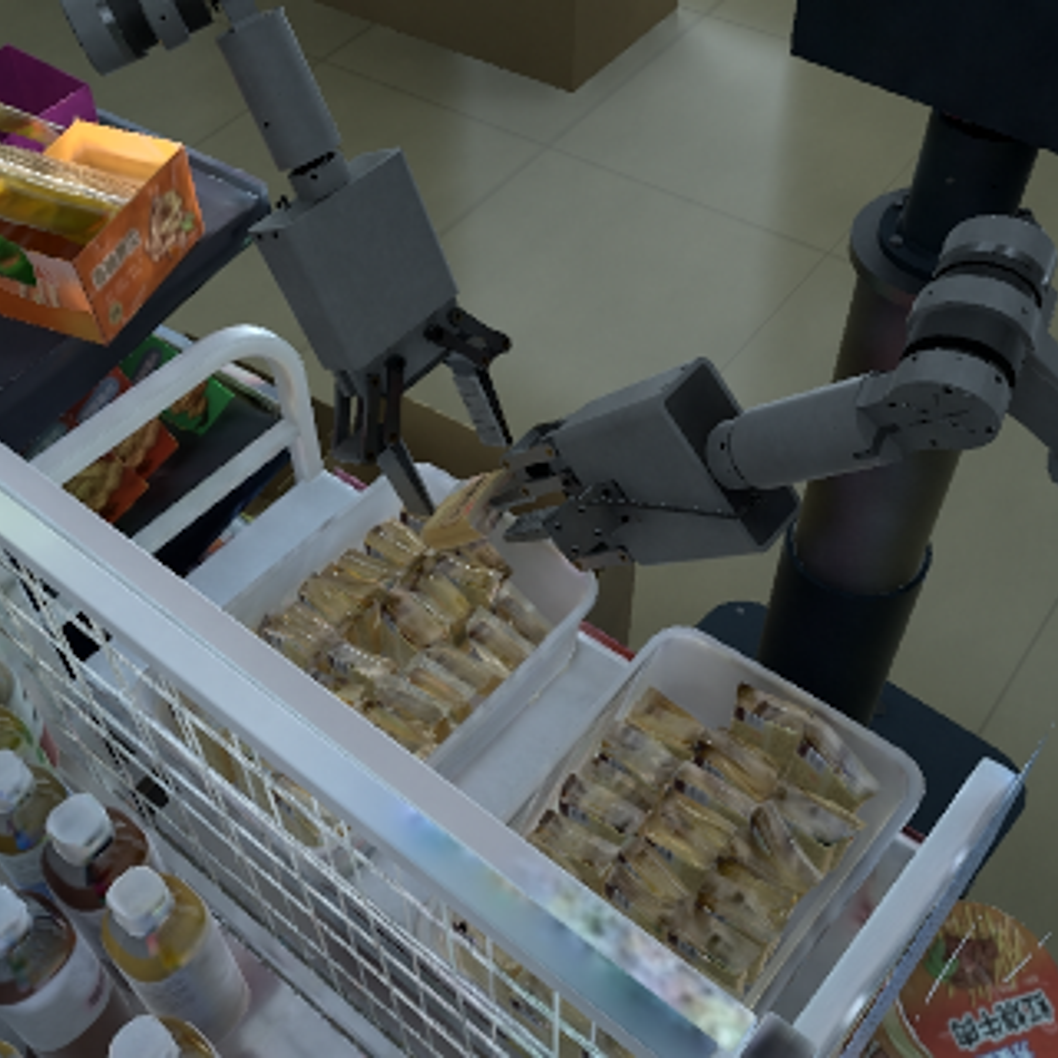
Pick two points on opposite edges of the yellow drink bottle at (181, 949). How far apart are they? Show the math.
Real span ≈ 5.8 cm
Opposite edges: (132, 985), (217, 924)
Span in the image = √((217 − 132)² + (985 − 924)²) = 105 px
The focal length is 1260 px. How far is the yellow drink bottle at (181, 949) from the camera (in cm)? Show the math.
Depth = focal length × real span ÷ span in the image = 1260 × 5.8 ÷ 105 = 69.6 cm
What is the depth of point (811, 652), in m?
1.420
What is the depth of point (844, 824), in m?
0.828
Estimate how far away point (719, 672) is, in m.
0.922
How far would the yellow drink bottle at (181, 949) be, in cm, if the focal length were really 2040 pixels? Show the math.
Depth = focal length × real span ÷ span in the image = 2040 × 5.8 ÷ 105 = 112.7 cm
